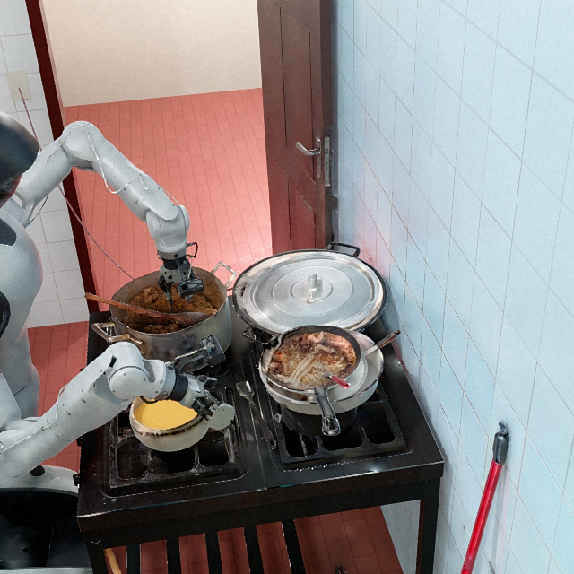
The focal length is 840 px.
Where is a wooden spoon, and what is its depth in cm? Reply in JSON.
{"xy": [181, 319], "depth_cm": 228.5}
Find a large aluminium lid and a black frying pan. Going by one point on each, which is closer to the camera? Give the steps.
Large aluminium lid: pixel (281, 309), depth: about 232.5 cm
Black frying pan: pixel (326, 343), depth: about 211.0 cm
Comparison: 211.0 < 232.5
Answer: black frying pan
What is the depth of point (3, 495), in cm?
258.3
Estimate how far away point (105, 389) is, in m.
1.690
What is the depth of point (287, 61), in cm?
305.2
